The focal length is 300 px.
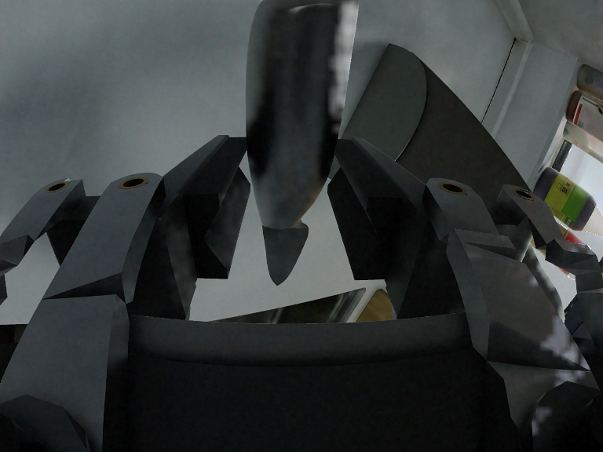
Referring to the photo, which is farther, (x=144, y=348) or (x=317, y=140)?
(x=317, y=140)

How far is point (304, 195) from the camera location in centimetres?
11.5

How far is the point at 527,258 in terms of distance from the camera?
22.9cm

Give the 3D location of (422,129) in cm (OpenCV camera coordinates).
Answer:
(11.2, -9.0, 24.7)

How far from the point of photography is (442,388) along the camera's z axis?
2.1cm

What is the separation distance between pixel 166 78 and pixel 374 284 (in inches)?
21.75

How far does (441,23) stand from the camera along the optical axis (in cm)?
29.3

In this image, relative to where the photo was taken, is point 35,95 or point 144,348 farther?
point 35,95

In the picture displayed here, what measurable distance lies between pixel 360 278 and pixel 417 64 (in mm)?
269

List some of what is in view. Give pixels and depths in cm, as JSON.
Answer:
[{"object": "brown bottle", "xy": [590, 108], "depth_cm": 31.2}, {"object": "small silver paring knife", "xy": [305, 49], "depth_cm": 6.1}]

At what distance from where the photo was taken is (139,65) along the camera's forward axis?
0.173m

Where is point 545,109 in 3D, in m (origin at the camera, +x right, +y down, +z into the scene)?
(0.462, -0.221, 0.394)

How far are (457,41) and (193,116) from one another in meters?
0.375

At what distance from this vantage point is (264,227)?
0.152m

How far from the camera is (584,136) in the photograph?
37.2 cm

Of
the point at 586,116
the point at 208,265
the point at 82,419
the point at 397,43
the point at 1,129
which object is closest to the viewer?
the point at 82,419

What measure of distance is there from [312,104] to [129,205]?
0.055 meters

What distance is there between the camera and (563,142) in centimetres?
45.2
